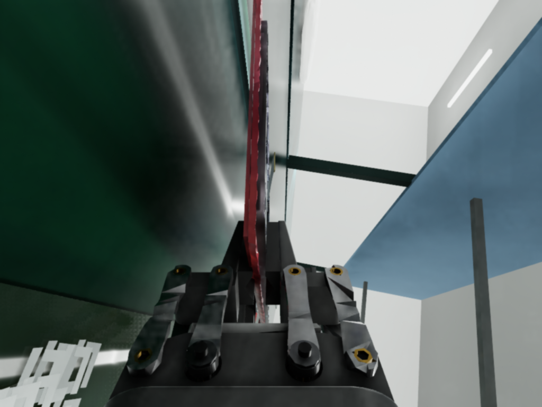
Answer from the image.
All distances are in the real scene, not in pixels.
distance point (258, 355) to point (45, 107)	5.0 inches
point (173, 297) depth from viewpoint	5.3 inches
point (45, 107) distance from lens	5.0 inches
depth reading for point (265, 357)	4.4 inches
